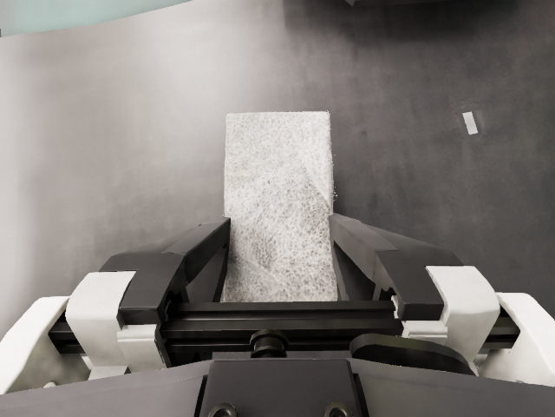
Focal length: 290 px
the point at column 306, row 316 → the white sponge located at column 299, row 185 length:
80 millimetres
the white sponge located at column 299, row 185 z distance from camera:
153 millimetres
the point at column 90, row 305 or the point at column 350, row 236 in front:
The point at column 90, row 305
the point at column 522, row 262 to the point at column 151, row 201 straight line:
260 millimetres
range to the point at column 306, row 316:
87 millimetres
